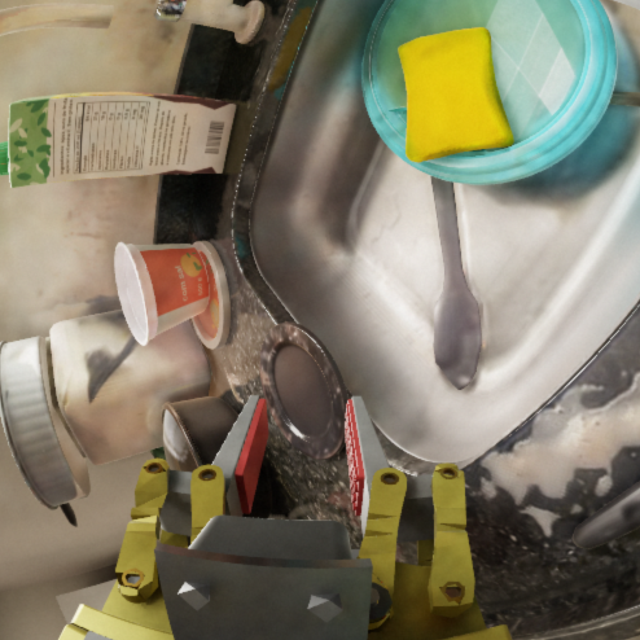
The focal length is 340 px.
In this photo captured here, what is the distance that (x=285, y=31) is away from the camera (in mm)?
198

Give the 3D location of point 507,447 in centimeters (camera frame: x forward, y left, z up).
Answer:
(13.5, -8.9, -6.0)

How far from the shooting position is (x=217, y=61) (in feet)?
0.892

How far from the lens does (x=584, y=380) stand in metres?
0.103

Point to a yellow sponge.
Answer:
[469,99]

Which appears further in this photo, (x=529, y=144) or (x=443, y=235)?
(x=443, y=235)

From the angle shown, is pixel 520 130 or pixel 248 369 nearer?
pixel 520 130

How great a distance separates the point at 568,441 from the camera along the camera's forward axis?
110 millimetres

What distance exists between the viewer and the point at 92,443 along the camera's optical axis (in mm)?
372

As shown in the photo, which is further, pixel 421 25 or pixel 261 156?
pixel 261 156

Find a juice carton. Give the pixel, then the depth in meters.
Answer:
[183, 140], 0.260 meters

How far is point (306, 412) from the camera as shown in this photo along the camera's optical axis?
25.8cm

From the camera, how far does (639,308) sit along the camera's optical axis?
0.083 m

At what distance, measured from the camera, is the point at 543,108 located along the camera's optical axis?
147 millimetres

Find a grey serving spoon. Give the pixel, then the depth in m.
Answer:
(450, 332), 0.278 m

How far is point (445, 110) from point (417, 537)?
23.9 cm

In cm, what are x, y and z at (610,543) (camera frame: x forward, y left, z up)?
(8.9, -13.5, -10.4)

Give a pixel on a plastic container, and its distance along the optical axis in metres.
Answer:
[166,289], 0.325 metres

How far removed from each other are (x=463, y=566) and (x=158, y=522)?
82 millimetres

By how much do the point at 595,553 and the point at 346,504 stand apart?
19.1cm

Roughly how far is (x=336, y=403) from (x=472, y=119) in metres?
0.208
